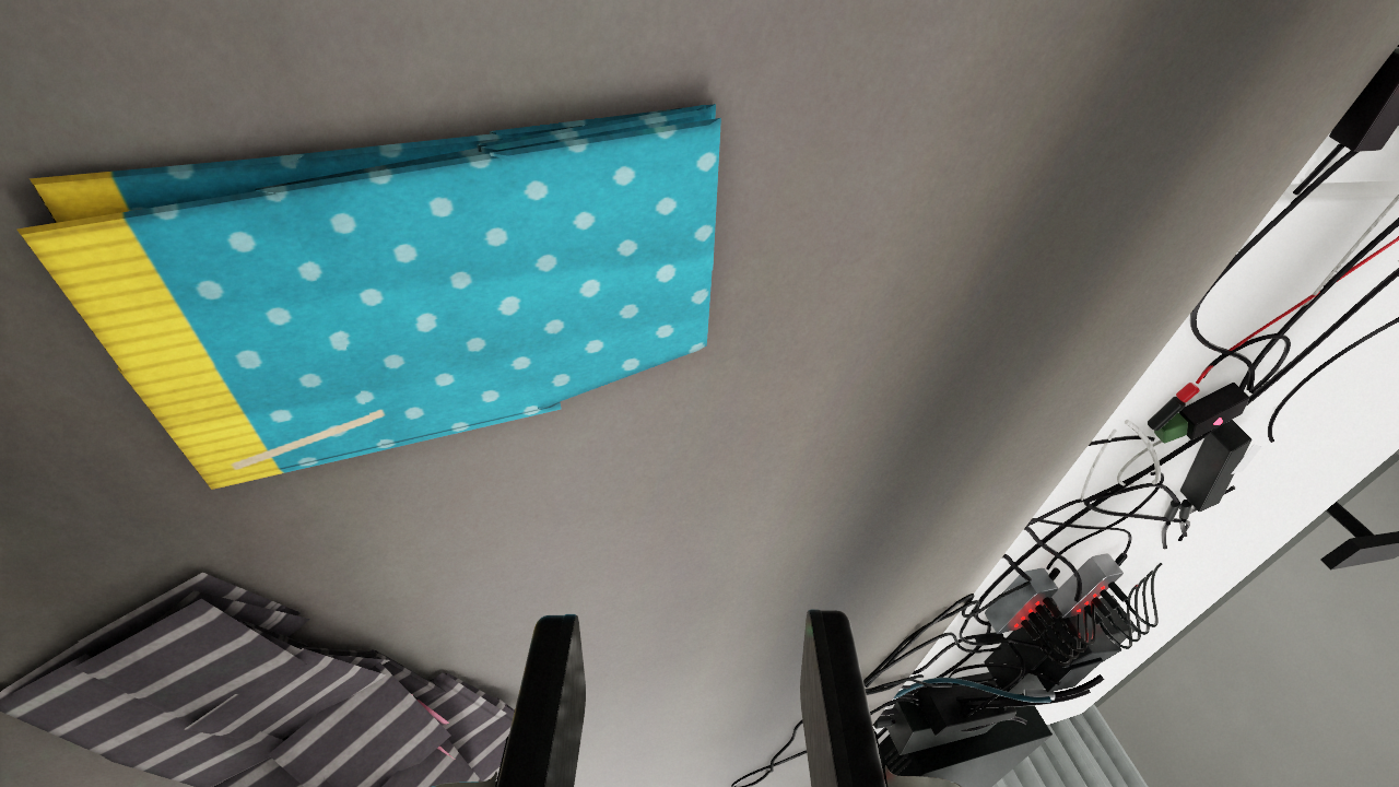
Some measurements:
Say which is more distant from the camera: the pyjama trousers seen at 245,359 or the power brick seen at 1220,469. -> The power brick.
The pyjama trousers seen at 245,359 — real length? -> That's around 24.8 cm.
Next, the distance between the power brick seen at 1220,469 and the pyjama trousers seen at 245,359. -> 82.8 cm
